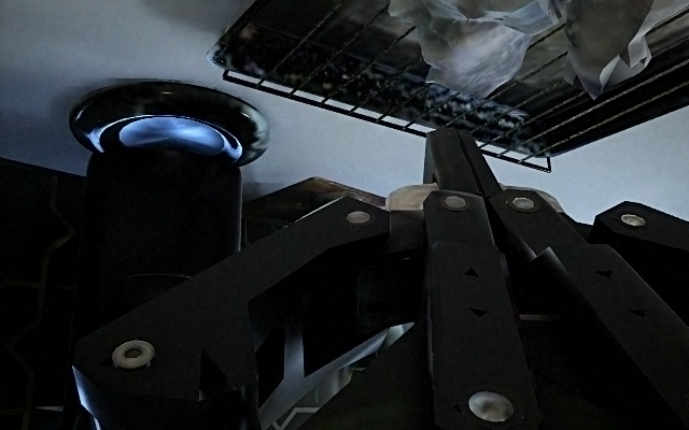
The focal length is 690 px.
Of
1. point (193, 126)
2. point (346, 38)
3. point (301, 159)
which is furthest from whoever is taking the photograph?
point (301, 159)

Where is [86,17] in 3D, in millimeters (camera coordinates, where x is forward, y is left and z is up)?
(405, 151, 115)

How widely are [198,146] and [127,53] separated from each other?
0.432 ft

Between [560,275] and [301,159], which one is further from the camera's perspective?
[301,159]

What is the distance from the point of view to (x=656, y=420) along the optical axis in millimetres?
79

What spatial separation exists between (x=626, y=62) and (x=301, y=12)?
0.591ft

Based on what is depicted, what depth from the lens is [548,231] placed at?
11.9cm

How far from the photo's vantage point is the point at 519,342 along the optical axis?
0.279ft

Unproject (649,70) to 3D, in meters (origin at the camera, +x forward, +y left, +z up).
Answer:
(0.470, -0.207, 0.098)

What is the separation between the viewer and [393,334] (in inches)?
28.74

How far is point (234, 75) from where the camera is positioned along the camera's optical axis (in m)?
0.475

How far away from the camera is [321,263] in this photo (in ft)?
0.363

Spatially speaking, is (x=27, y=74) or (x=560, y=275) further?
(x=27, y=74)

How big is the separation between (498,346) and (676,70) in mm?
445

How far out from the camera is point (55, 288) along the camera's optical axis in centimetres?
62.6

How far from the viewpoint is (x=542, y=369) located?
92 millimetres

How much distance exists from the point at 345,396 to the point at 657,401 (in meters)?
0.036
